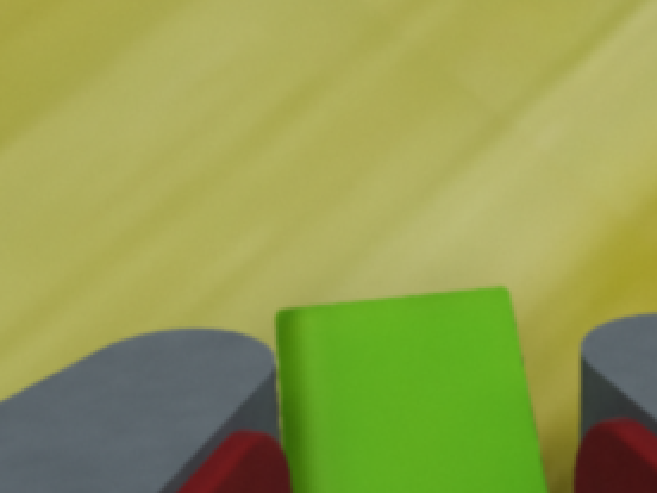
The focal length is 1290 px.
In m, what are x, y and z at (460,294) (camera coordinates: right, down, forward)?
(0.016, 0.006, 0.154)

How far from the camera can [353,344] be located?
152 mm

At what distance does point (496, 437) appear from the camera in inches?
5.68

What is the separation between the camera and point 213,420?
0.113 meters

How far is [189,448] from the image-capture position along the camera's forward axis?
0.109 m

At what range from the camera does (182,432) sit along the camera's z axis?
0.366ft

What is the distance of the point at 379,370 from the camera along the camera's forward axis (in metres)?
0.150

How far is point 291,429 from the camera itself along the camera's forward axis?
0.146m

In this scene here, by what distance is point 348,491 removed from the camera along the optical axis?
14.2 centimetres

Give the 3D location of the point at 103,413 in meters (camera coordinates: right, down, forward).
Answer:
(-0.020, 0.015, 0.116)

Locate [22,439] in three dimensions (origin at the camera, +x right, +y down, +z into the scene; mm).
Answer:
(-26, 16, 112)

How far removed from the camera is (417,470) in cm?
14.3
